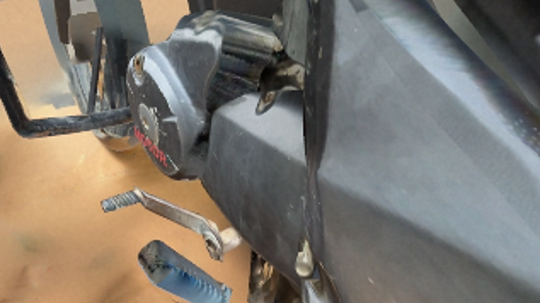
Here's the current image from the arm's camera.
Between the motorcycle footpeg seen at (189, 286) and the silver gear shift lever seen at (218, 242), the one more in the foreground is the motorcycle footpeg.
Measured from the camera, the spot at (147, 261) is 22.0 centimetres away.
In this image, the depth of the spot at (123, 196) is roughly 37.5 centimetres.
